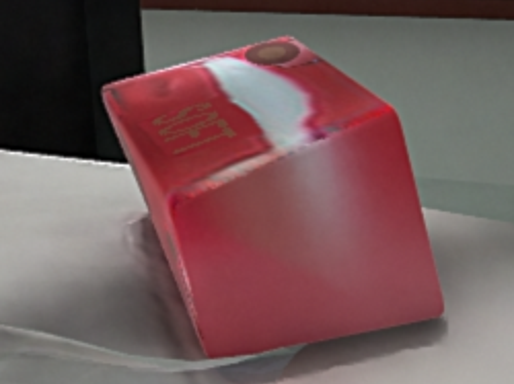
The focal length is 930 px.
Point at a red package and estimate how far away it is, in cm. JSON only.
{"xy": [255, 239], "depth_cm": 28.2}
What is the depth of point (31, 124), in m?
0.927
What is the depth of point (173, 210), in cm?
27.3
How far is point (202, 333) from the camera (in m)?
0.283
